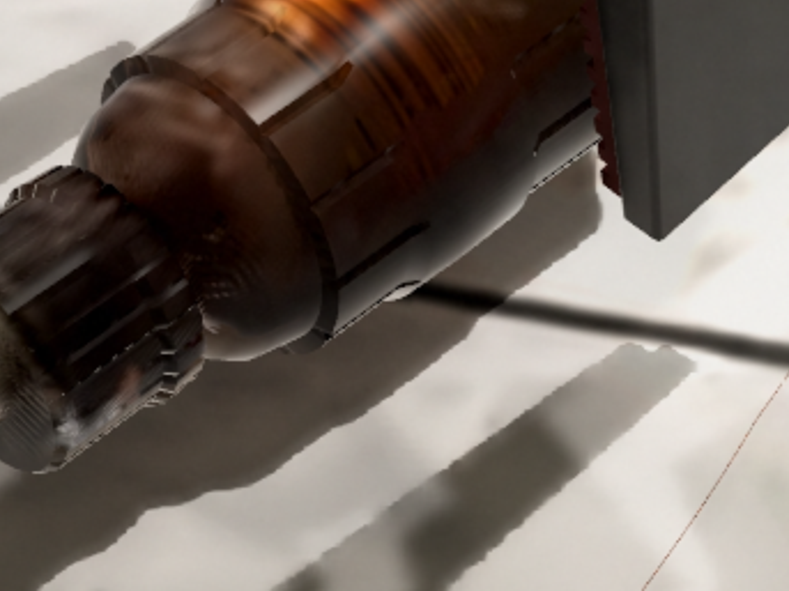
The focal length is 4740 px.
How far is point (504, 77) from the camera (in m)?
0.459
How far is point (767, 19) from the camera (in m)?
0.436
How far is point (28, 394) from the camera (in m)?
0.442
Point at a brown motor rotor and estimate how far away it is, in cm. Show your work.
Position in the image: (295, 106)
Opposite edges: (135, 52), (328, 341)
Apparent size = sqrt((328 - 135)^2 + (341 - 52)^2) = 348 px
True size ≈ 3.4 cm
Depth = focal length * true size / apparent size = 4740 * 3.4 / 348 = 46.3 cm
